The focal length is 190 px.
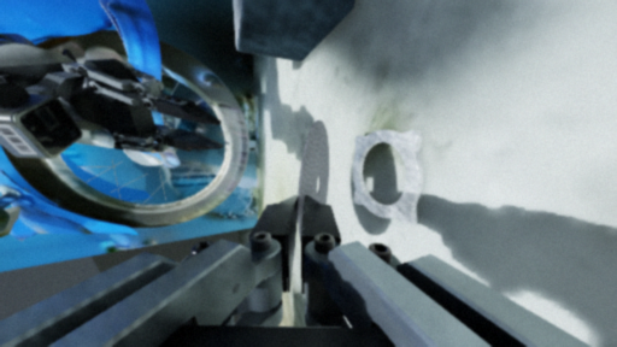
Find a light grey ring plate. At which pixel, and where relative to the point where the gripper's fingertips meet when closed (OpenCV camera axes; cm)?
(411, 194), offset (8.5, 0.0, 3.0)

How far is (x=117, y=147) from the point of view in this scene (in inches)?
8.43

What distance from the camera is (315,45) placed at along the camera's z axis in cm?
27.9

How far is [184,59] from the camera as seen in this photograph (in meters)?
0.522

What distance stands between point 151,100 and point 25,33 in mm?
528

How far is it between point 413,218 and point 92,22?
0.745m

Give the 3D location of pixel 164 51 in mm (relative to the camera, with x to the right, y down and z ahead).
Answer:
(-374, -318, 499)

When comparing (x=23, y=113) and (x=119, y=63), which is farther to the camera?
(x=119, y=63)

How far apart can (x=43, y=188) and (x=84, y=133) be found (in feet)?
0.700

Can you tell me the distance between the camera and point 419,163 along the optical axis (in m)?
0.145

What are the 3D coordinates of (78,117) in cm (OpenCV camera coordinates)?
(-23.6, -5.8, 19.8)

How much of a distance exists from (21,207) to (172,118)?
41.0 centimetres

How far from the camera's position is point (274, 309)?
5.1 cm

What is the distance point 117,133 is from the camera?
0.678ft

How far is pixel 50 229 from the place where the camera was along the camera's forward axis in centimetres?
52.8

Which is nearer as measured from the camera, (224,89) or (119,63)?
(119,63)

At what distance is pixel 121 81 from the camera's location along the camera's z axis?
173mm

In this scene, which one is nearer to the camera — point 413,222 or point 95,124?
point 413,222
